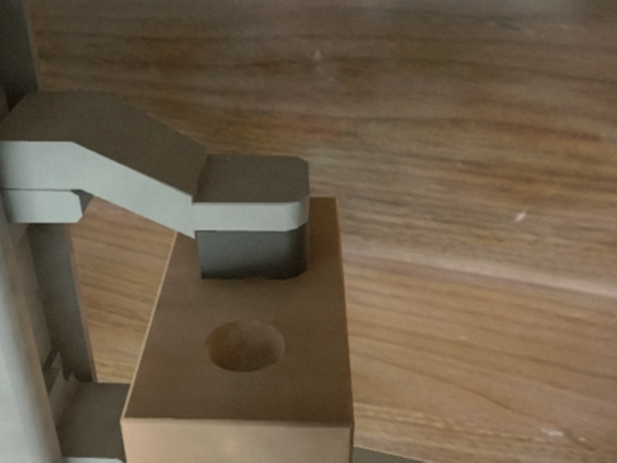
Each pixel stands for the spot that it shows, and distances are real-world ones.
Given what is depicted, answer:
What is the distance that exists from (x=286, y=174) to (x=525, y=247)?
0.177 metres

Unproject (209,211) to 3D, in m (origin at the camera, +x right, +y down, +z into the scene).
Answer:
(-0.015, -0.003, 0.115)

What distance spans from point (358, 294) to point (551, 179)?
90 millimetres

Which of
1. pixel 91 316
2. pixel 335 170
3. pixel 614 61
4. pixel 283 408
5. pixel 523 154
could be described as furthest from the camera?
pixel 91 316

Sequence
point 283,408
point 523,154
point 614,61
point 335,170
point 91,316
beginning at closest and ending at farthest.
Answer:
point 283,408
point 614,61
point 523,154
point 335,170
point 91,316

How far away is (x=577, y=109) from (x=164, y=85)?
0.148 m

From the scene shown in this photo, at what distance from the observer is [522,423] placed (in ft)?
1.052

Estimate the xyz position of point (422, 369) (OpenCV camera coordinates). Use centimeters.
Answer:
(4.9, 5.9, 31.9)

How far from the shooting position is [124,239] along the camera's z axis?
1.065 feet

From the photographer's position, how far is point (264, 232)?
0.383 feet

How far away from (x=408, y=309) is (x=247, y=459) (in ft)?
0.700

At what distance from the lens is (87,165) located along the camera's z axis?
0.109 metres

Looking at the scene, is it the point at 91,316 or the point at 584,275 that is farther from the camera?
the point at 91,316

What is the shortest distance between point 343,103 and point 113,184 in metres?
0.166

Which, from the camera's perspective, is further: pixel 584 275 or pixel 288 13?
pixel 584 275

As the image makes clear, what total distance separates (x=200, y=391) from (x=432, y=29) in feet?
0.592

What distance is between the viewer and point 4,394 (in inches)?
4.86

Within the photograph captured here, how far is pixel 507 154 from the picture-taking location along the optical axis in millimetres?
262

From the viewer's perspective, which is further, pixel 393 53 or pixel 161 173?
pixel 393 53

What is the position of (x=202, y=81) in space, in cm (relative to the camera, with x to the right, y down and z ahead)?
(-3.9, -5.6, 27.7)

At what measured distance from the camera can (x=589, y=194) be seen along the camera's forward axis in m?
0.262

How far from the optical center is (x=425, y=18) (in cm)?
24.5

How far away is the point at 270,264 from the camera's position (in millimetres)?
120
